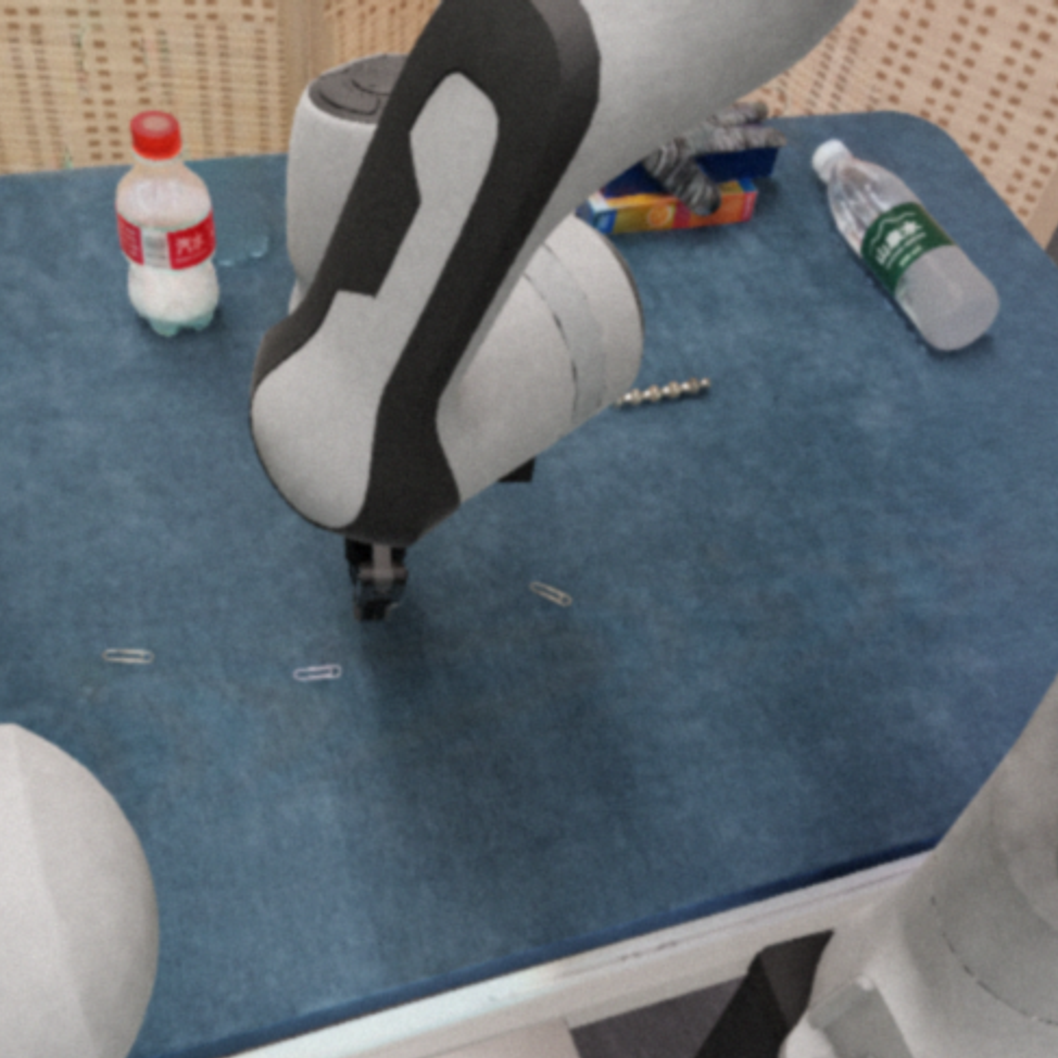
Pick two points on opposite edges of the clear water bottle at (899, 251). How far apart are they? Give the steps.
Physical size ≈ 6.2 cm
Edges: (873, 273), (935, 222)
Size in pixels = √((935 − 873)² + (273 − 222)²) = 80 px
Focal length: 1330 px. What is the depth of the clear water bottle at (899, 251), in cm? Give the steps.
Distance = focal length × physical size / size in pixels = 1330 × 6.2 / 80 = 103.1 cm
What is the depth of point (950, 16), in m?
1.475
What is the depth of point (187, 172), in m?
0.876
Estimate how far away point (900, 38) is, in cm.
151.8
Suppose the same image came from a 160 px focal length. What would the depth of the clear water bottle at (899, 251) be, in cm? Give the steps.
Distance = focal length × physical size / size in pixels = 160 × 6.2 / 80 = 12.4 cm
